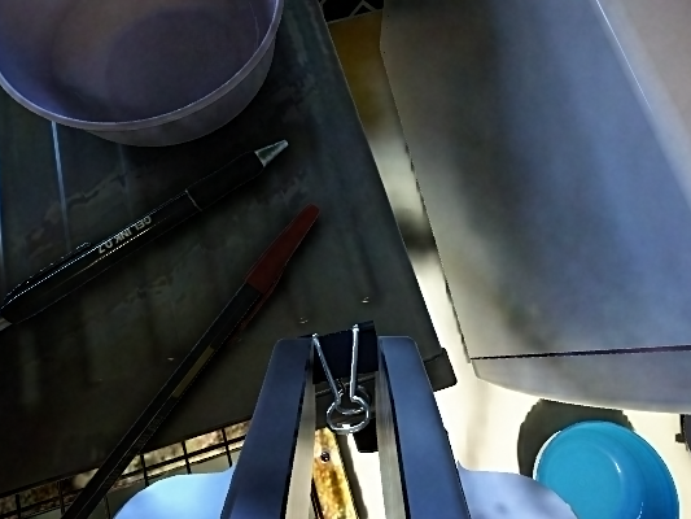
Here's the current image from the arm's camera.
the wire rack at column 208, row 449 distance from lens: 25.1 cm
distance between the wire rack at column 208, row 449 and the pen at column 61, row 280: 15.0 cm
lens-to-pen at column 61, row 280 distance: 15.6 cm
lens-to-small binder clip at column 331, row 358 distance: 7.2 cm
